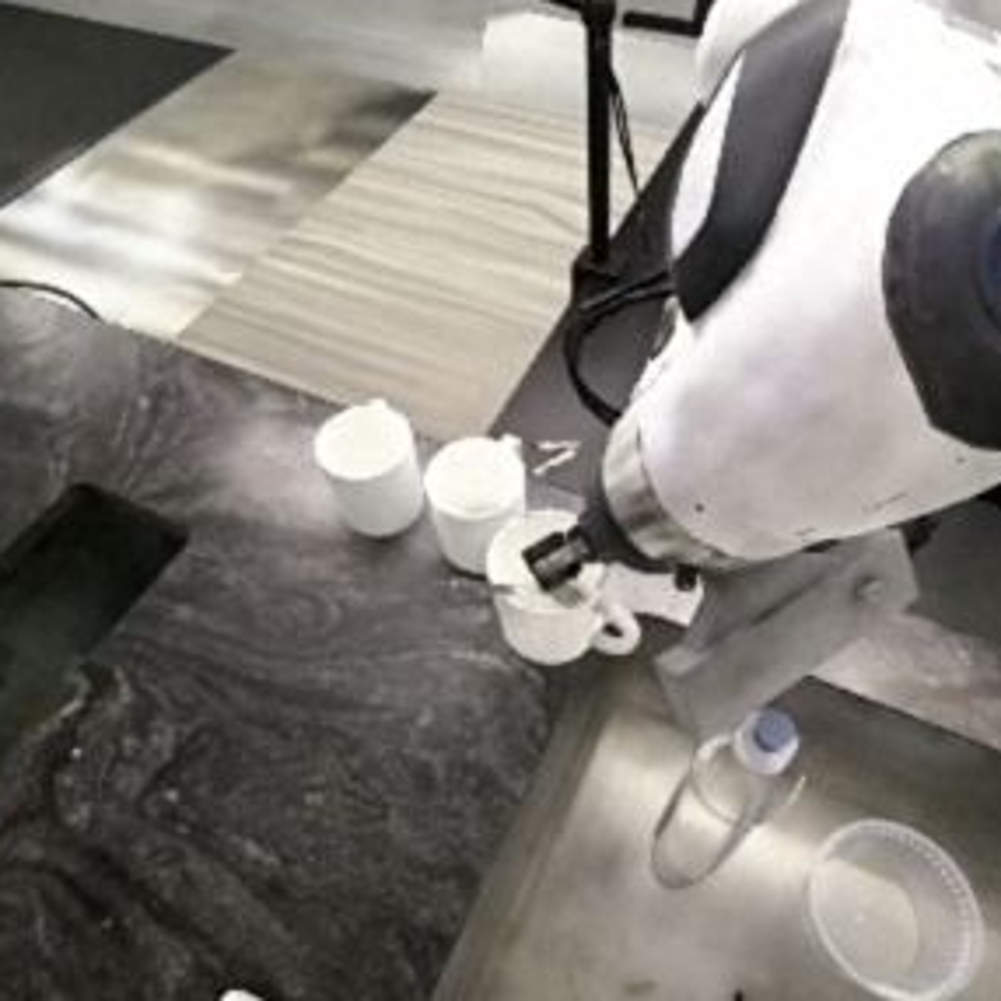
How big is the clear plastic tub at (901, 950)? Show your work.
True size ≈ 12.7 cm
Edges: (857, 982), (934, 844)
Apparent size = √((934 − 857)² + (982 − 844)²) = 158 px
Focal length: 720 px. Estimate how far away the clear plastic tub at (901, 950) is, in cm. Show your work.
Depth = focal length × true size ÷ apparent size = 720 × 12.7 ÷ 158 = 57.9 cm
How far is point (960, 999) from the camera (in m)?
0.546
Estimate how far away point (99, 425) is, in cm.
71.9
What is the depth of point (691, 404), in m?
0.228
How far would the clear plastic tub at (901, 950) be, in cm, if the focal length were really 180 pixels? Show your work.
Depth = focal length × true size ÷ apparent size = 180 × 12.7 ÷ 158 = 14.5 cm
